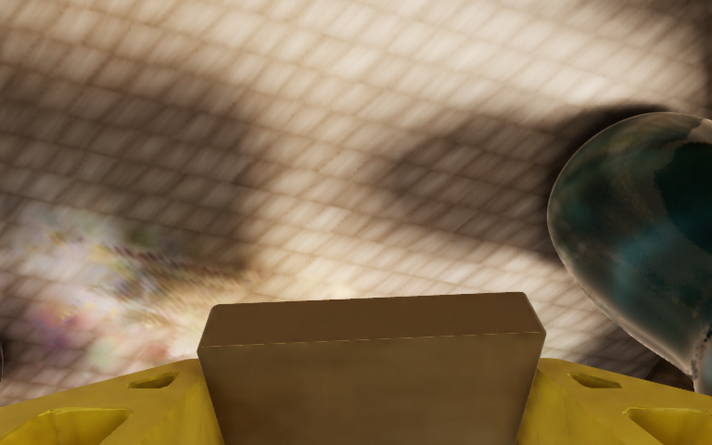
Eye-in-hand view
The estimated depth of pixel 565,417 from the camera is 6.6 centimetres.
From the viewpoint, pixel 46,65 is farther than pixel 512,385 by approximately 6.2 centimetres.
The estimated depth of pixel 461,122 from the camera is 15.3 centimetres.
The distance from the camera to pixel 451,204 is 16.6 centimetres.
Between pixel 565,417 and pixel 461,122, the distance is 10.3 centimetres.
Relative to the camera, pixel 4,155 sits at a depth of 14.9 centimetres.
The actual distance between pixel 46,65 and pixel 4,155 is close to 3.2 centimetres.
